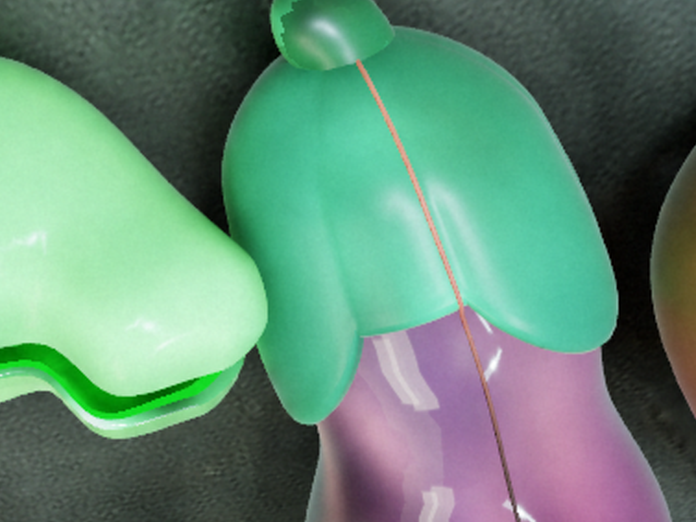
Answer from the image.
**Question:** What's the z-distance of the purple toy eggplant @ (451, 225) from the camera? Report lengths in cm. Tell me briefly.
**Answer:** About 7 cm from the camera.

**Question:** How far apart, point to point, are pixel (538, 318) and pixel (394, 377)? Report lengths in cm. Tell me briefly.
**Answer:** That's roughly 1 cm.

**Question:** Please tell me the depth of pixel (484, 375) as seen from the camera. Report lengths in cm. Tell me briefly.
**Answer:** It's roughly 8 cm from the lens.

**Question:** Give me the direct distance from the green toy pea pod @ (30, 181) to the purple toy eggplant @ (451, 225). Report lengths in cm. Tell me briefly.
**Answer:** About 3 cm apart.

